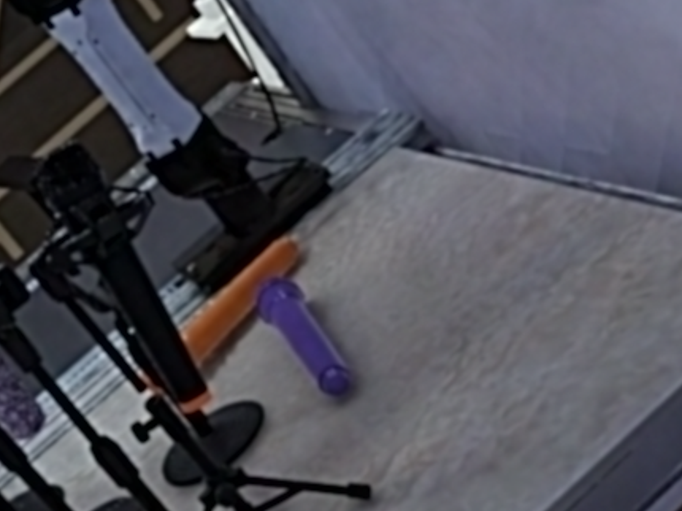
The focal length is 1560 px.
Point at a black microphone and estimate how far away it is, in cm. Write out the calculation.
Position in the image: (127, 286)
Opposite edges: (112, 253), (195, 410)
Span in the image = √((195 − 112)² + (410 − 253)²) = 178 px
Actual span ≈ 14.7 cm
Distance = focal length × actual span ÷ span in the image = 1560 × 14.7 ÷ 178 = 128.8 cm
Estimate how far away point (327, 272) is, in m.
1.623
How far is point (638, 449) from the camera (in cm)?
108.9
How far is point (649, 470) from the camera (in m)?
1.094
